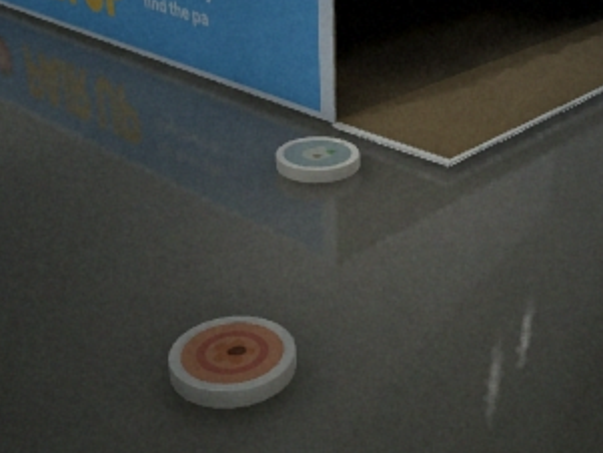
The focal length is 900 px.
**By what amount is point (451, 7) deeper than point (187, 267)? Tell me briefly.**
That's about 137 mm.

**Estimate how far from the lens point (269, 111) is. Tell me briefly.**
That's 216 mm.

**Figure out whether point (411, 97) or point (155, 303) is nearer the camera. Tell me briefly.**
It's point (155, 303).

**which one is more distant point (399, 281) or point (179, 75)
Tell me briefly.**
Point (179, 75) is farther.

**Based on this photo, what's the distance between point (269, 111) and point (451, 7)? Tell me briefly.**
103 mm or so.

**Estimate how far point (179, 75) lies from point (399, 281) in the physical scene. Tell me briefly.**
Just about 117 mm.

**Let me check the distance from point (155, 303) to point (411, 97). Tell me briefly.**
Straight line: 97 mm.

